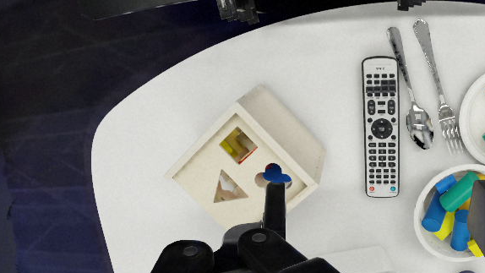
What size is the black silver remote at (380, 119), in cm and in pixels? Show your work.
Real size ≈ 20.5 cm
Opposite edges: (380, 55), (380, 197)
Size in the image = 197 - 55 = 142 px
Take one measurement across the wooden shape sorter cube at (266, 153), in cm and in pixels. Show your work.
Real size ≈ 18.1 cm
Opposite edges: (208, 213), (299, 121)
Size in the image = sqrt((299 - 208)^2 + (213 - 121)^2) = 129 px
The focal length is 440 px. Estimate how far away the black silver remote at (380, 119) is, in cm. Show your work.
Depth = focal length * real size / size in the image = 440 * 20.5 / 142 = 63.5 cm
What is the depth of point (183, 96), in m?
0.647
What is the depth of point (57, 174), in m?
1.598
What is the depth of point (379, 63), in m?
0.575
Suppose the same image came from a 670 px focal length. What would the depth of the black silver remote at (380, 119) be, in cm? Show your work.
Depth = focal length * real size / size in the image = 670 * 20.5 / 142 = 96.7 cm
